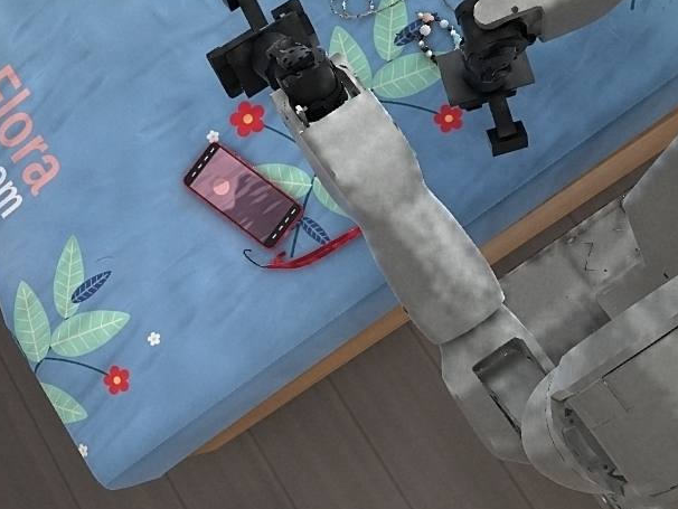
The range from the camera to the spot at pixel x=605, y=301 is 1181 mm.
The red phone at x=228, y=187 lies at a distance from the spot at pixel x=565, y=26 of about 484 mm.
The red strap at x=290, y=264 sits 1059 mm from the camera.
